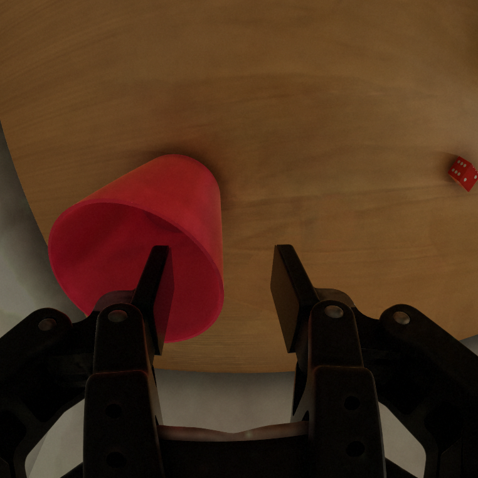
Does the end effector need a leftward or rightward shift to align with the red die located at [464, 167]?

It's right for the red die located at [464, 167].

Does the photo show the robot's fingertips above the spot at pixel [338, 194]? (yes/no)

No.

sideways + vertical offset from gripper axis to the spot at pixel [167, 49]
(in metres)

It's 0.030 m left and 0.094 m up in the gripper's frame.

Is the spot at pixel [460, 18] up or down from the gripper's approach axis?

It's up in the gripper's frame.

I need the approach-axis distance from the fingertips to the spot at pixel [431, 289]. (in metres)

That'd be 0.060 m.

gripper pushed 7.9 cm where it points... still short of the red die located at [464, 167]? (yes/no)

no

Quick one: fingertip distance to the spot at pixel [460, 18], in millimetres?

205 mm in a straight line.

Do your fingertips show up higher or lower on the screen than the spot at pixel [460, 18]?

The fingertips are lower in the image.

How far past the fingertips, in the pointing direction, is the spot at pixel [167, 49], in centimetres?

6.6 cm forward.

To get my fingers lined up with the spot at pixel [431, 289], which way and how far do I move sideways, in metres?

Just about 0.190 m right.

